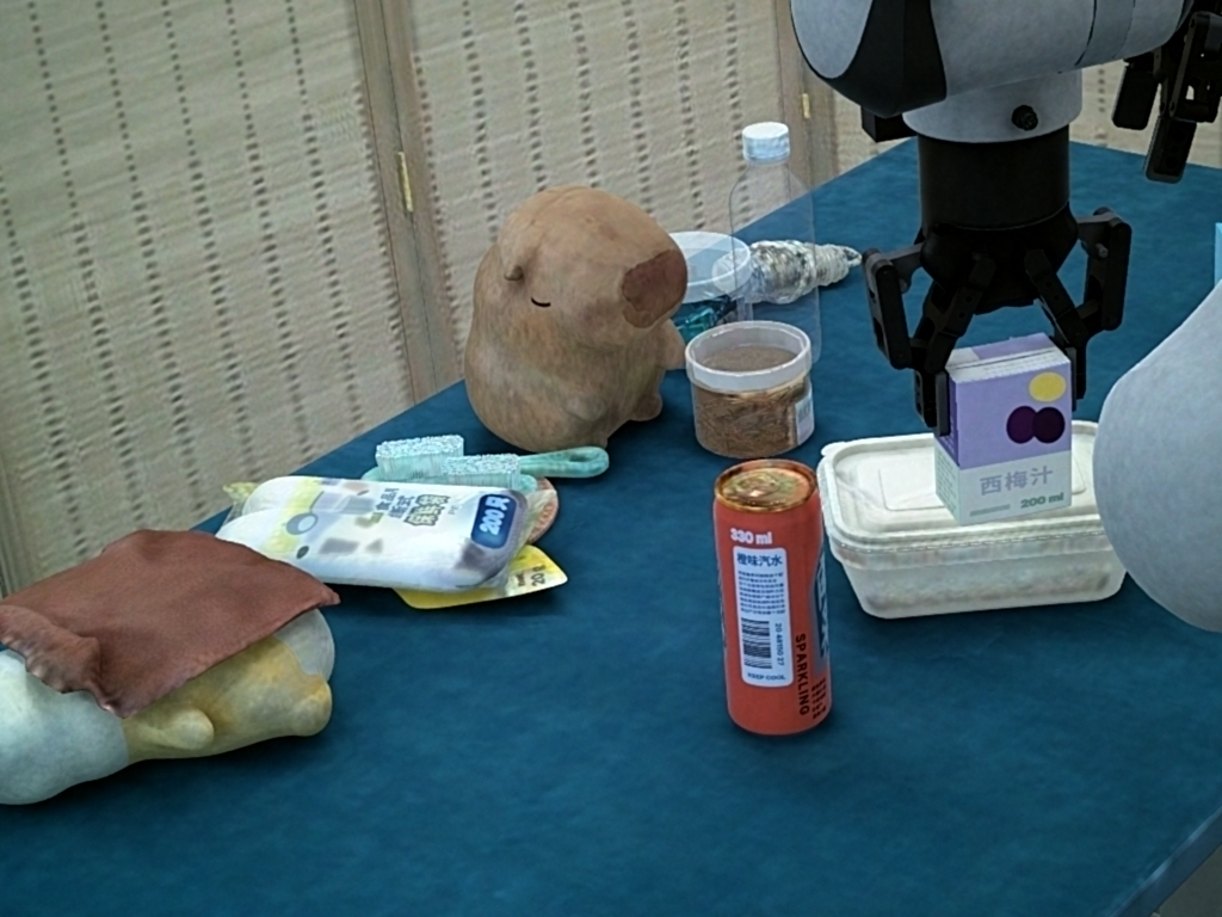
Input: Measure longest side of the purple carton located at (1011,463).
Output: I'd guess 0.3 ft.
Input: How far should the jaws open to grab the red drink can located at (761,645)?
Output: Close to 0.2 ft.
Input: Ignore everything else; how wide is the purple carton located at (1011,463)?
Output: My estimate is 0.2 ft.
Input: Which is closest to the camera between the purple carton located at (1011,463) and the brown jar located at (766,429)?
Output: The purple carton is closest.
